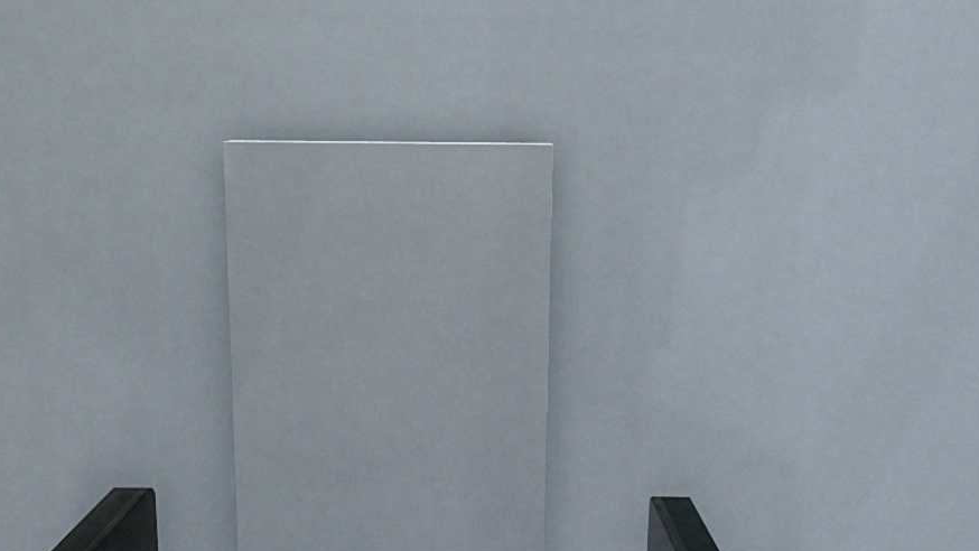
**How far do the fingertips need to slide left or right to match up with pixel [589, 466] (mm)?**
Right 36mm.

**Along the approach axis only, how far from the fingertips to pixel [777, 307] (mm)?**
20mm.

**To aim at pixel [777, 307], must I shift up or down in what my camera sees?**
Up.

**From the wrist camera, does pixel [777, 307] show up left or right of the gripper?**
Right.

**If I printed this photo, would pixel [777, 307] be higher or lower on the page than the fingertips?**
Higher.

